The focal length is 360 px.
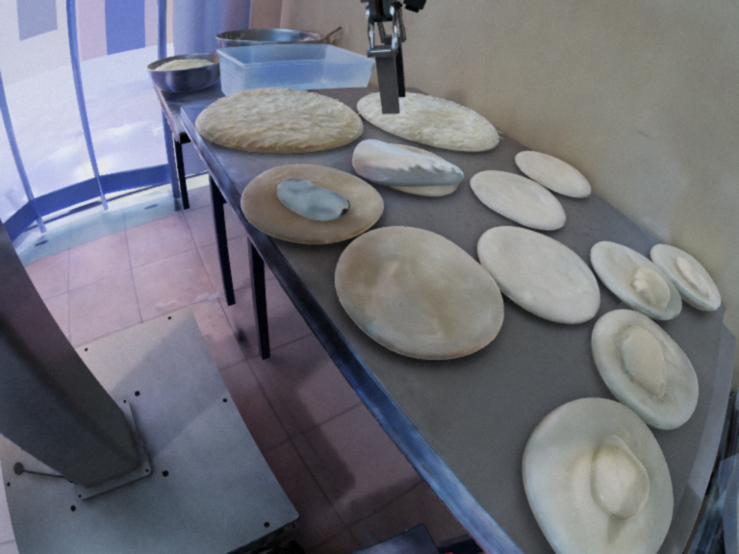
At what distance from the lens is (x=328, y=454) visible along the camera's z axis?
0.932m

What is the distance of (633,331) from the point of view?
0.995ft

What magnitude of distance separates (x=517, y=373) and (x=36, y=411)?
1.773 feet

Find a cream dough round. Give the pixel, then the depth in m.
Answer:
[655, 387], 0.255 m

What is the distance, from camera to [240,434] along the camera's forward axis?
2.047ft

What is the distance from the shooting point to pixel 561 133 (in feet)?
2.060

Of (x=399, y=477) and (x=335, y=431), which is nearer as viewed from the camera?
(x=399, y=477)

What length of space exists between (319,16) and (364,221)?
48.03 inches

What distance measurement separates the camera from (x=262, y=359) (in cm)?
111.6

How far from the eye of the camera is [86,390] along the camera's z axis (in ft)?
1.340

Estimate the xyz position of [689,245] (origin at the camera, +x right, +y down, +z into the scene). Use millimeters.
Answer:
(575, -56, 474)

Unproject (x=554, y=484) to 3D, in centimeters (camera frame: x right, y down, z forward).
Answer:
(12.5, 14.0, 19.6)

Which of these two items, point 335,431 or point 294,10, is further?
point 294,10

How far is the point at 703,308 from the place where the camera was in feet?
1.231

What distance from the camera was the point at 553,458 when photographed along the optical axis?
8.33 inches

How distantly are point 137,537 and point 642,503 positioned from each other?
717mm

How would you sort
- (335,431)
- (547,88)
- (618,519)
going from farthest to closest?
1. (335,431)
2. (547,88)
3. (618,519)

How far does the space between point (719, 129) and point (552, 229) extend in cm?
38.3
